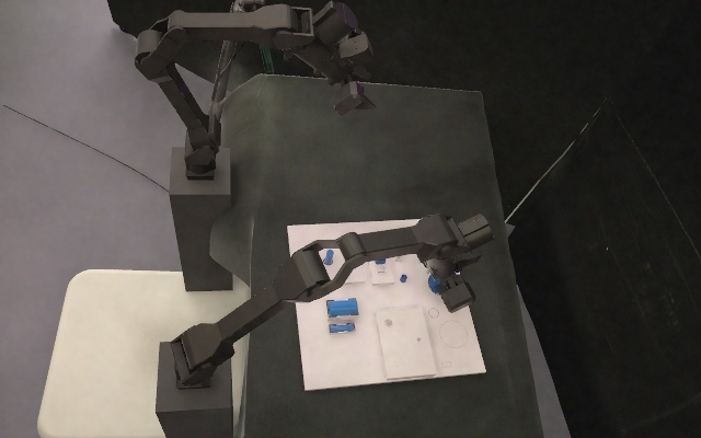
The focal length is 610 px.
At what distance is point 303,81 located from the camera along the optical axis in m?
1.680

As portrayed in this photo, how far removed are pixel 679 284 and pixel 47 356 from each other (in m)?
1.815

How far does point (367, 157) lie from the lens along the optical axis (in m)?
1.570

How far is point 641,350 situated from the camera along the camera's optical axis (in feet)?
5.483

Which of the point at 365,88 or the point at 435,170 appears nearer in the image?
the point at 435,170

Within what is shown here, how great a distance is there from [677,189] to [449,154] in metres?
0.558

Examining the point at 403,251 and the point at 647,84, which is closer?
the point at 403,251

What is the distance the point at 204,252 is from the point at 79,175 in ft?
2.946

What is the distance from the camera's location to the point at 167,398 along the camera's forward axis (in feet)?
3.874

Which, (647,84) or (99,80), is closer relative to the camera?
(647,84)

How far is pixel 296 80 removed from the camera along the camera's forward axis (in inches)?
66.04

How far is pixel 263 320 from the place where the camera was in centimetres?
107.1

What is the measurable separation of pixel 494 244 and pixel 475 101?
46.7 cm

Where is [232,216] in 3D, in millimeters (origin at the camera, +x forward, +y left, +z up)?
(1493, 286, 7)

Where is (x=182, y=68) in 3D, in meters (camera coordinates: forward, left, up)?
(2.642, 0.722, 0.647)

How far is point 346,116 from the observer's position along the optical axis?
1.634 meters

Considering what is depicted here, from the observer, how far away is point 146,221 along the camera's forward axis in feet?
7.278
